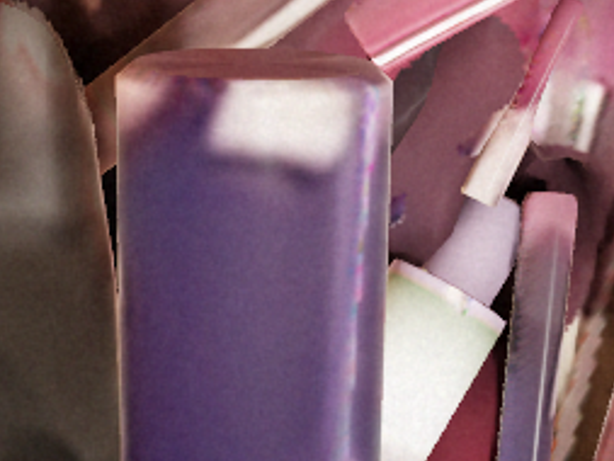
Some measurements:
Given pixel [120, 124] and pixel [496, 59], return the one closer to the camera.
pixel [120, 124]

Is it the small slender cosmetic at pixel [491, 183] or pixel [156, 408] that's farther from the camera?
small slender cosmetic at pixel [491, 183]

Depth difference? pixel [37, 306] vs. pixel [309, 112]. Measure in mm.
95

